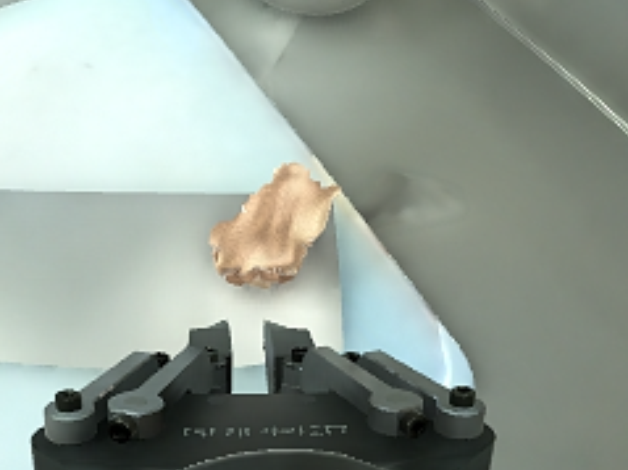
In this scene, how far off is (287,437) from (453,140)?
0.312 m

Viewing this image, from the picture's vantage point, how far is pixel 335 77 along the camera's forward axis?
0.424 metres

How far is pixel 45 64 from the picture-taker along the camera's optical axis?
38.7cm

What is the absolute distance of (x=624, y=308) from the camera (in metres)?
0.347

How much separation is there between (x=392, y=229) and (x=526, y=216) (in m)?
0.087

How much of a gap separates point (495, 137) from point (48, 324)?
0.964 ft

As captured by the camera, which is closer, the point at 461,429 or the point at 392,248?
the point at 461,429

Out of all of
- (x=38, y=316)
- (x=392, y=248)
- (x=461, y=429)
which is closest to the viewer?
(x=461, y=429)

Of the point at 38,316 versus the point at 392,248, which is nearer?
the point at 38,316

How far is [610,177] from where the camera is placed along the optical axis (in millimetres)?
403

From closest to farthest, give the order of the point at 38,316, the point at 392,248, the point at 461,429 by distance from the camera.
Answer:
the point at 461,429 → the point at 38,316 → the point at 392,248

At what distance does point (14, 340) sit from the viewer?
0.277 metres

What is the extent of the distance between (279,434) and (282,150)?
25.9 centimetres

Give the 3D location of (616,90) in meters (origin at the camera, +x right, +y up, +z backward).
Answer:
(0.223, 0.098, -0.428)

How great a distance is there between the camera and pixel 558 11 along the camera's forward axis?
437 mm

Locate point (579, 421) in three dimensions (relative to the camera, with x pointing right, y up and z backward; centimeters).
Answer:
(13.8, -9.7, -30.7)

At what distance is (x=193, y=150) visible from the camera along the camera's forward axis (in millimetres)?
360

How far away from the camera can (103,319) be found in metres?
0.288

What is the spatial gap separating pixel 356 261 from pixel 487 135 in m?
0.143

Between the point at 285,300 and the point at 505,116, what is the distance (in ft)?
0.710

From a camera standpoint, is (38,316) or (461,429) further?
(38,316)

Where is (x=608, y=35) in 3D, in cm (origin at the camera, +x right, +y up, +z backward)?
(21.3, 13.4, -41.1)

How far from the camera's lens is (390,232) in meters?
0.358
